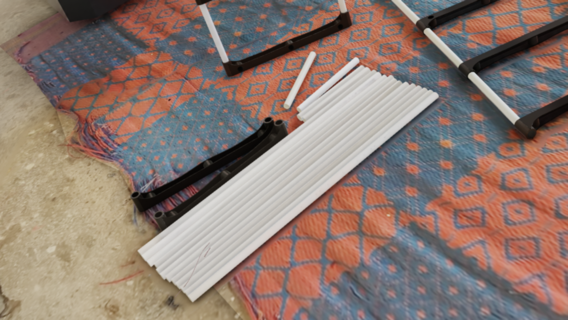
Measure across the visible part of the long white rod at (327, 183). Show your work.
Physical size ~ 57.1 cm
Endpoints: (190, 299), (437, 93)
Size in the image = sqrt((437 - 190)**2 + (299 - 93)**2) = 322 px
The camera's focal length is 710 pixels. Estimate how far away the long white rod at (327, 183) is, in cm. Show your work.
Depth = focal length * physical size / size in the image = 710 * 57.1 / 322 = 125.9 cm
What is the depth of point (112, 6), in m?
1.931
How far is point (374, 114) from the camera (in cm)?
130.2
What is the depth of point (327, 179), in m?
1.210
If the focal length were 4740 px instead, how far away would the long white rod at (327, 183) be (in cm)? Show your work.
Depth = focal length * physical size / size in the image = 4740 * 57.1 / 322 = 840.5 cm
